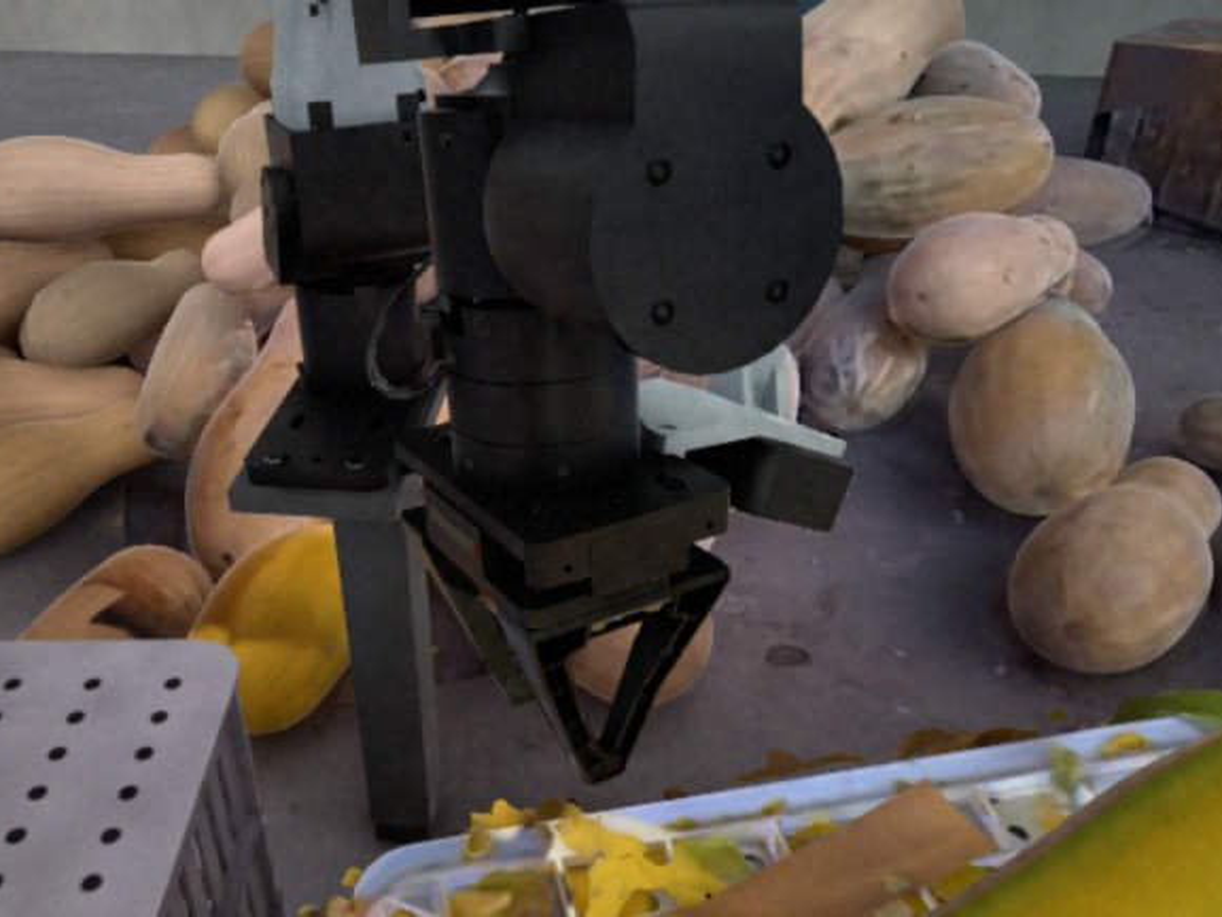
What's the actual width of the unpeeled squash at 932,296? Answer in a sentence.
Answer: It measures about 12.5 cm.
